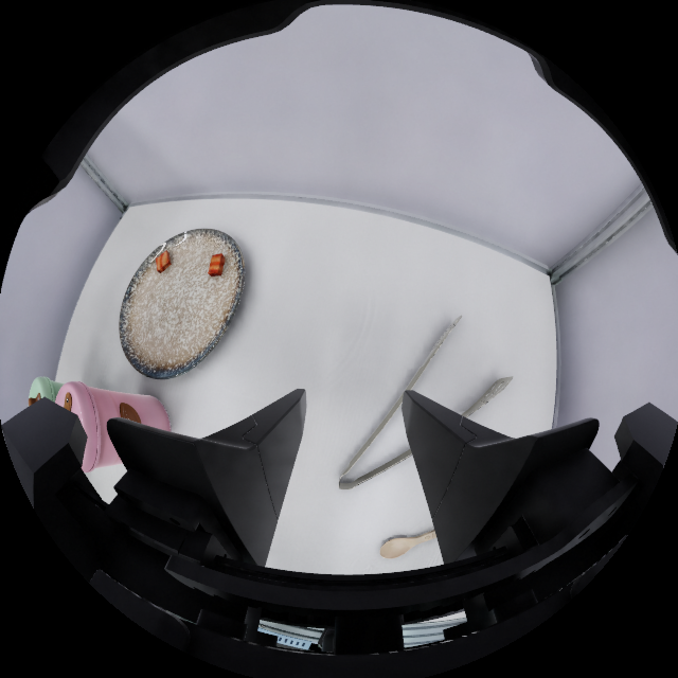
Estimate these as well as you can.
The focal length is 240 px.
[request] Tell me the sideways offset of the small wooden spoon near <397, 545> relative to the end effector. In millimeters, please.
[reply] Right: 73 mm
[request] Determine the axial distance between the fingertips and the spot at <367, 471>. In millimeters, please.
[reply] 126 mm
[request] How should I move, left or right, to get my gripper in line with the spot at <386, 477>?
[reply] Right
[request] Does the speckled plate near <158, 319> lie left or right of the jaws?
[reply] Left
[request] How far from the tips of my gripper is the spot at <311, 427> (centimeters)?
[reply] 21.1 cm
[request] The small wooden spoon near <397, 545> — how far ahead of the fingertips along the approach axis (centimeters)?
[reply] 6.1 cm
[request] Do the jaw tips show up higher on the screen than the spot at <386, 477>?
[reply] Yes
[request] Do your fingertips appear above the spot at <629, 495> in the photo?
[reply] Yes
